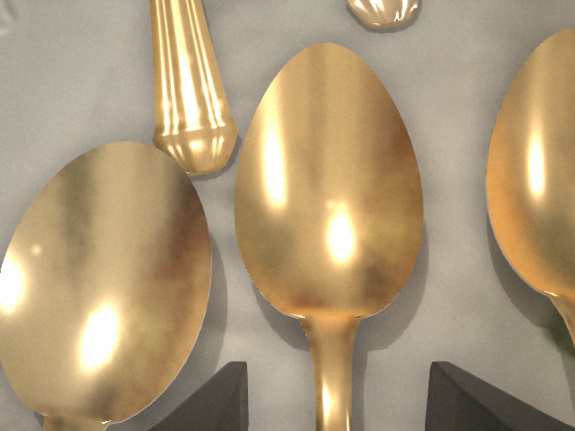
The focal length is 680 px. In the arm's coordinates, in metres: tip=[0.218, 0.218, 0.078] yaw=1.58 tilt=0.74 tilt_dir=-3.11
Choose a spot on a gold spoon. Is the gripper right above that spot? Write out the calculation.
Gold spoon: pixel (332, 136)
Spot straight below the gripper: (333, 404)
Error right in the image ≈ 0.001 m
Error up in the image ≈ 0.050 m
Image right, in the arm's axes = (cos(yaw), sin(yaw)) = (cos(1.58), sin(1.58)) = (-0.009, 1.000)
Image up, in the arm's axes = (-sin(yaw), cos(yaw)) = (-1.000, -0.009)
Move = error right × image right + error up × image up = 0.001 × (-0.009, 1.000) + 0.050 × (-1.000, -0.009) = (-0.050, 0.001) m
Goal = tip + move = (0.218, 0.218) + (-0.050, 0.001) = (0.168, 0.219) m
Distance to move = √((-0.050)² + 0.001²) = 0.050 m
Lined up (within 0.02 m)? 0.050 ≥ 0.02, so no
